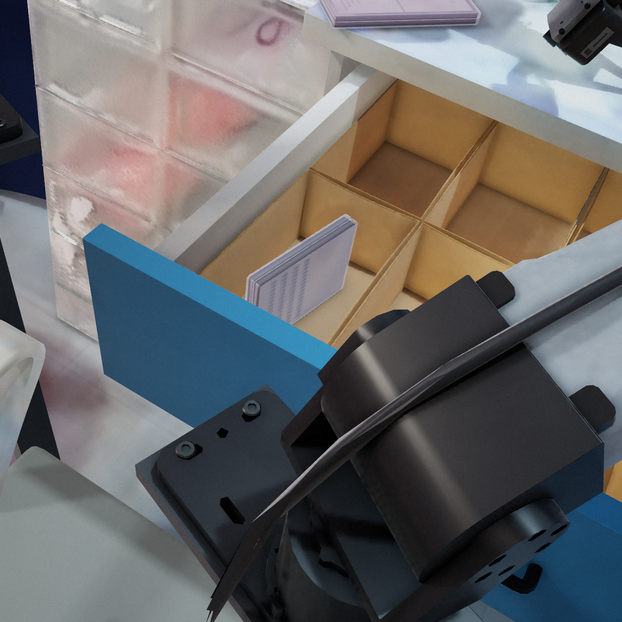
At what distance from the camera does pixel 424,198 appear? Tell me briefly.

The camera is 75.0 centimeters from pixel 424,198.

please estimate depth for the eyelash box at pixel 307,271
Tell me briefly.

Somewhere near 57.8 centimeters.

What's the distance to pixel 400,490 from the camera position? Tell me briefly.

Depth: 21.8 centimeters.

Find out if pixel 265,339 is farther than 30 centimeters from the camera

Yes

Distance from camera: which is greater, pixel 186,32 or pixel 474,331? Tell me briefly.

Pixel 186,32 sits farther back.

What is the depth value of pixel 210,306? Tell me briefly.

It's roughly 45.6 centimeters from the lens.

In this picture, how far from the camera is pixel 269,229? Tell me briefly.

It's roughly 61.9 centimeters from the lens.

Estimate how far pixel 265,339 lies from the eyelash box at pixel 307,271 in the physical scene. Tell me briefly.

Straight line: 14.4 centimeters.

